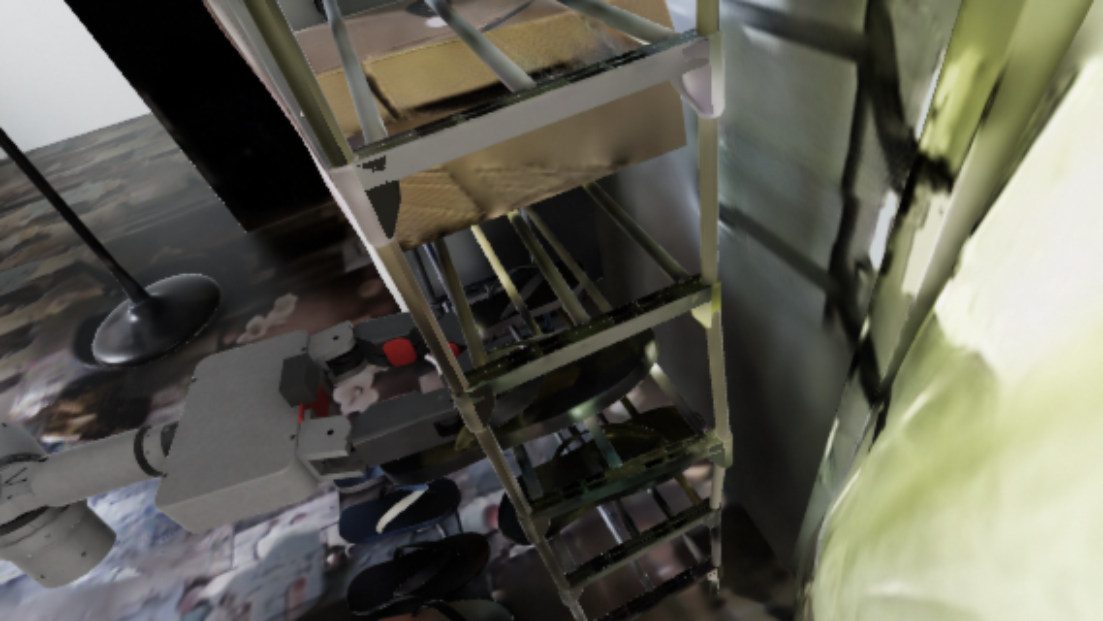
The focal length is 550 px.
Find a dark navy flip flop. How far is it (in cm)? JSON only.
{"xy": [394, 513], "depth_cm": 97.6}
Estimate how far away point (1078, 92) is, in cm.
26.5
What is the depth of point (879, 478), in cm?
45.5
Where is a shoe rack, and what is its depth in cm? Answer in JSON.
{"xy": [576, 90], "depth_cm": 27.3}
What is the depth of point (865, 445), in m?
0.508
